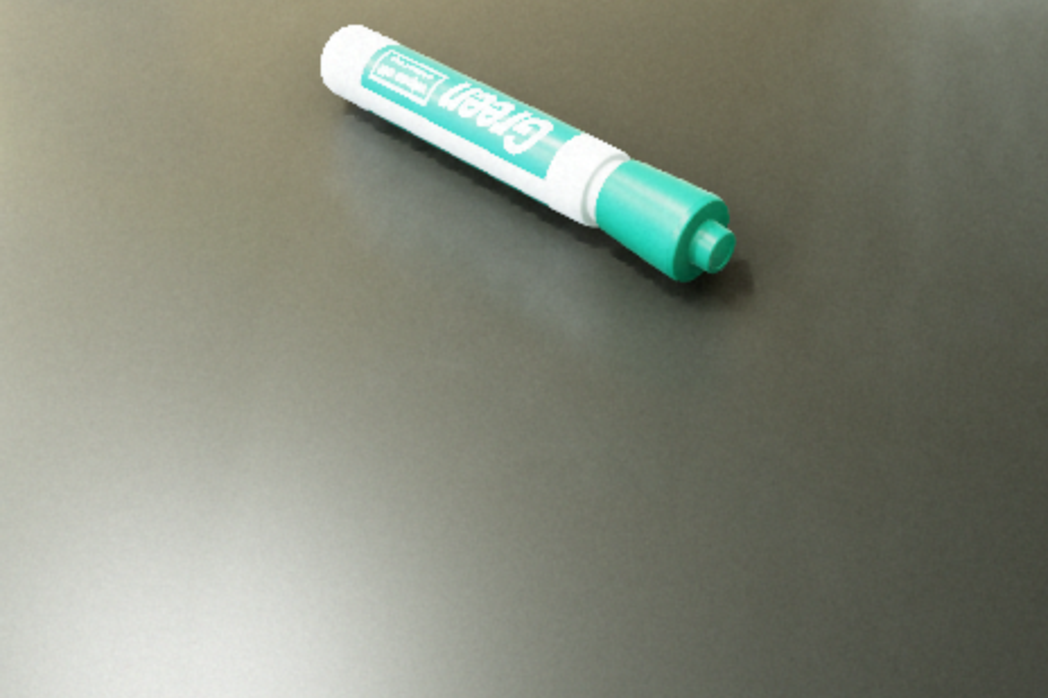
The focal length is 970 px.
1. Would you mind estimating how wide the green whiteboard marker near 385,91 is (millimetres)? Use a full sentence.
A grasp on the green whiteboard marker near 385,91 requires a jaw opening of about 18 millimetres.
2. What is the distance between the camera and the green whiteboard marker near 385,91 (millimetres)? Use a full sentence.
Seen from the camera, the green whiteboard marker near 385,91 lies at a depth of 232 millimetres.
